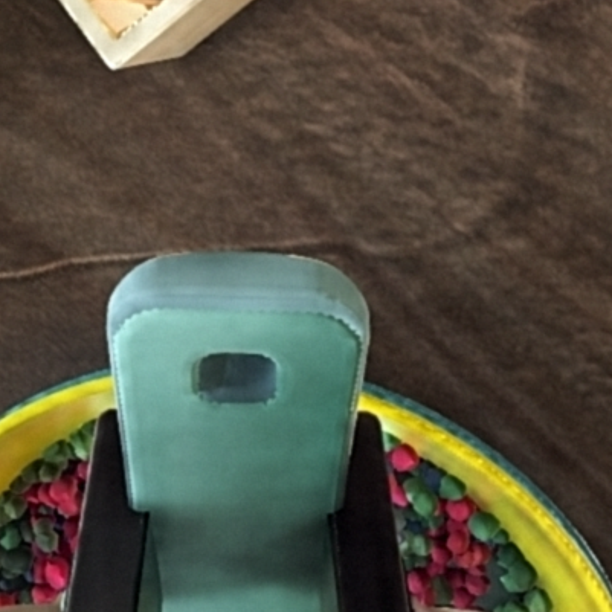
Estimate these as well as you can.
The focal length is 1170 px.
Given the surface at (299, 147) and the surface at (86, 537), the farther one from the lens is the surface at (299, 147).
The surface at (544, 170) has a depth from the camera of 28.2 centimeters.
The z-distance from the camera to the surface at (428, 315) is 29.4 centimeters.
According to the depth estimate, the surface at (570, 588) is 23.8 centimeters from the camera.
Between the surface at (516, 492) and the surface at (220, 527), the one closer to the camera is the surface at (220, 527).
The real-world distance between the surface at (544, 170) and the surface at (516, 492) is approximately 9.1 centimeters.
